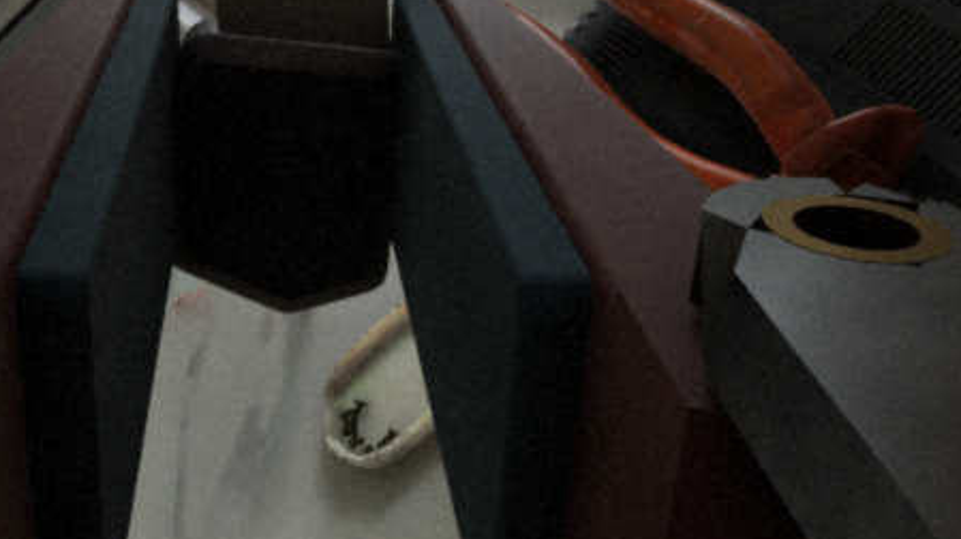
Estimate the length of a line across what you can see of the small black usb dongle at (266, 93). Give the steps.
Real size: about 1.8 cm
Endpoints: (173, 93), (400, 93)
Size in pixels = 400 - 173 = 227 px
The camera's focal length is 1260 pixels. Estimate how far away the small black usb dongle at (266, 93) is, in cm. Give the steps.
Distance from the camera = focal length * real size / size in pixels = 1260 * 1.8 / 227 = 10.0 cm
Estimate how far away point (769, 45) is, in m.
0.295
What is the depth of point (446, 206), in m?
0.074
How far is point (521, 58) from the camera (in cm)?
8.1
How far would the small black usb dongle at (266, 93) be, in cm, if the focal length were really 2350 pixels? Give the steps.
Distance from the camera = focal length * real size / size in pixels = 2350 * 1.8 / 227 = 18.6 cm
